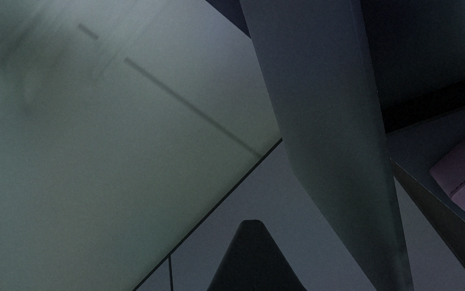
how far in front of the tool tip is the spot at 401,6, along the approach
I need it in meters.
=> 0.142 meters
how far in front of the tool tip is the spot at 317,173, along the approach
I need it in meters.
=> 0.067 meters
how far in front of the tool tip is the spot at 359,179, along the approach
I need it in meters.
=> 0.027 meters
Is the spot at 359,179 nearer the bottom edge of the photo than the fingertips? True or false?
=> False
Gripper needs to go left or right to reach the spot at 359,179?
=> Right
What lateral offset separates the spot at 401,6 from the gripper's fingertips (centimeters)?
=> 7.0 centimeters to the right
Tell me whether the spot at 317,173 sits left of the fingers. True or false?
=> False
